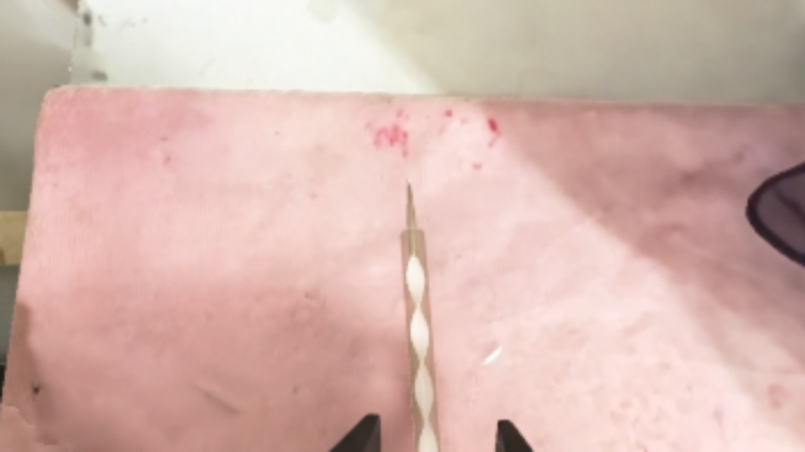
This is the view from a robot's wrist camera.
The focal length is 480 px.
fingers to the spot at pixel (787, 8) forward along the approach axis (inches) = 4
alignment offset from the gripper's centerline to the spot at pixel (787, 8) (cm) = 12 to the right, 10 up
